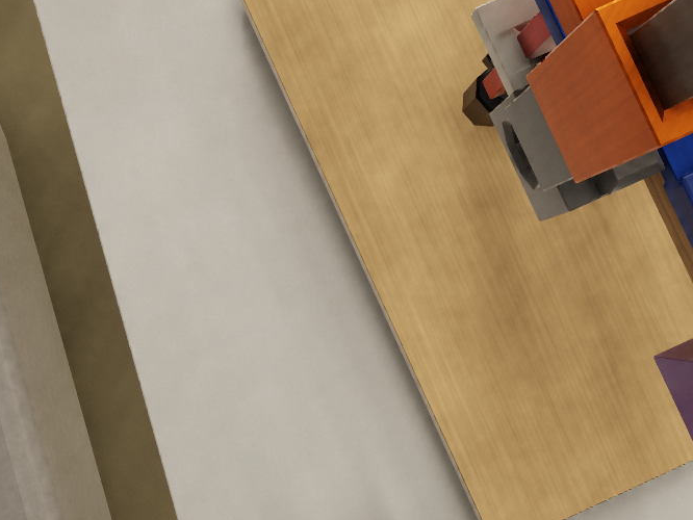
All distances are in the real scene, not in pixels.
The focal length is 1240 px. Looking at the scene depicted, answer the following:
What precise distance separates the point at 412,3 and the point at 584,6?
176 millimetres

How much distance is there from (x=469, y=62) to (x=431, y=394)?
0.09m

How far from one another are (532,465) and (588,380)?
0.03 metres

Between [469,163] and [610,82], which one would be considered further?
[469,163]

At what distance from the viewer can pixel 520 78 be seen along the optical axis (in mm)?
249

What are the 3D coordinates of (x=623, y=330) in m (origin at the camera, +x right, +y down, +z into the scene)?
(0.076, 0.019, 0.347)

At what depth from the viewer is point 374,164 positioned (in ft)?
1.13

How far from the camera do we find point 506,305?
345mm

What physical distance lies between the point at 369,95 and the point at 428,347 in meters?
0.07

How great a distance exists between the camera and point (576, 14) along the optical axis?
0.578ft

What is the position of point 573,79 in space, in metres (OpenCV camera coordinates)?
(0.030, -0.024, 0.167)

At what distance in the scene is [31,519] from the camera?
0.82 meters

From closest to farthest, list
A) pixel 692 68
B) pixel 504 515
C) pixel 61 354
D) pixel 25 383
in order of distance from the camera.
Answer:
pixel 692 68
pixel 504 515
pixel 25 383
pixel 61 354

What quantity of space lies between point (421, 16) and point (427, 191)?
0.162 ft

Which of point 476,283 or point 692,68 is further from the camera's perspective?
point 476,283

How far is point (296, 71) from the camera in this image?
345 millimetres

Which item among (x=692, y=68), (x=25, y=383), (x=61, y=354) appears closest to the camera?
(x=692, y=68)

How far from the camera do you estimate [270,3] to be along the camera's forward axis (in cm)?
34.5

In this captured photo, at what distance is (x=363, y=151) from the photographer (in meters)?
0.34

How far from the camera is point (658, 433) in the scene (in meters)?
0.35

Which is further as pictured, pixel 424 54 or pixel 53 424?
pixel 53 424

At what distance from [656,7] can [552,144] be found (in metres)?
0.05

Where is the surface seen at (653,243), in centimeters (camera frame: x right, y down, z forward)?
(8.5, -0.5, 34.8)
